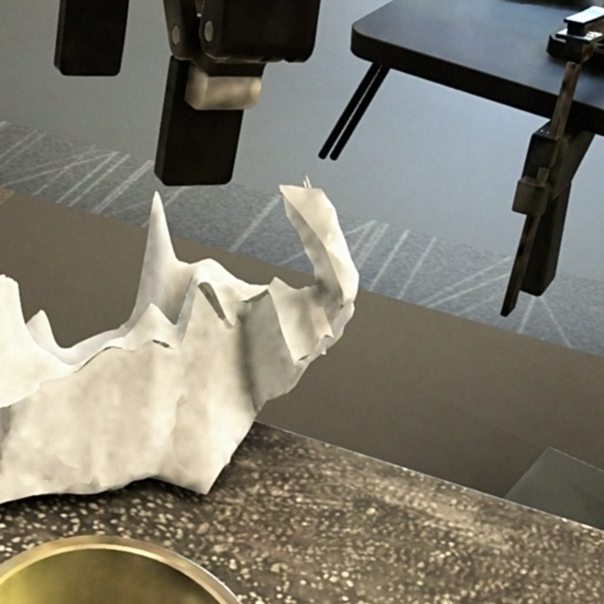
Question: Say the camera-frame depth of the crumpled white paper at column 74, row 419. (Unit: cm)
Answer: about 41.9 cm

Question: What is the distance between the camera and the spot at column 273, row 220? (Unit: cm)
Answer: about 236.8 cm

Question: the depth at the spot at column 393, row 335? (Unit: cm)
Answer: about 208.2 cm

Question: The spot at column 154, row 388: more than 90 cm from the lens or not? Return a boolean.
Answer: false

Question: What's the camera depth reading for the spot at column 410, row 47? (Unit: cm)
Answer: about 94.9 cm

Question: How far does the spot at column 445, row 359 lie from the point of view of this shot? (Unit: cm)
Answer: about 204.0 cm

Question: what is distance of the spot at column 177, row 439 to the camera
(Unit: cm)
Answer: about 42.6 cm

